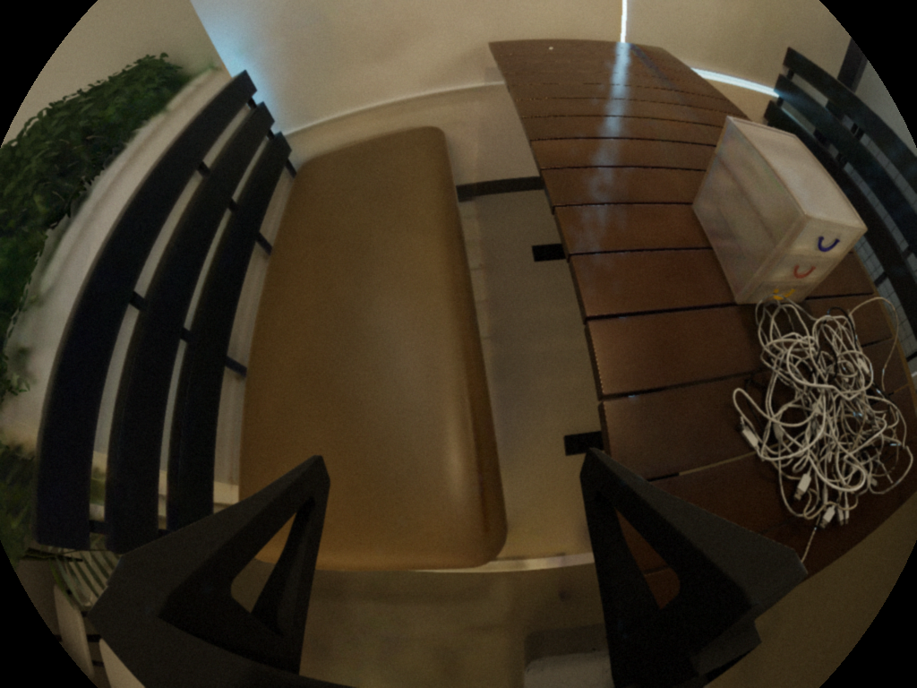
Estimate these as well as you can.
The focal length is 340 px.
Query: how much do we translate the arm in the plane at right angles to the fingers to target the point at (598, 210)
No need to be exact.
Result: Approximately 18 centimetres to the right and 7 centimetres up.
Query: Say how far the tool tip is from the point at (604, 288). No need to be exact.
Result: 31 centimetres in a straight line.
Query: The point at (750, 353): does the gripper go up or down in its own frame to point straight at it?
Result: In the tool frame, the vertical direction toward the point at (750, 353) is down.
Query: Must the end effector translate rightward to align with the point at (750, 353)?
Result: yep
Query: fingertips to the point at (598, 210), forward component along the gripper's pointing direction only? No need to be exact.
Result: 35 centimetres ahead.
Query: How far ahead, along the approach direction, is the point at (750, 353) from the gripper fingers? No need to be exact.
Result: The point at (750, 353) is 17 centimetres ahead.
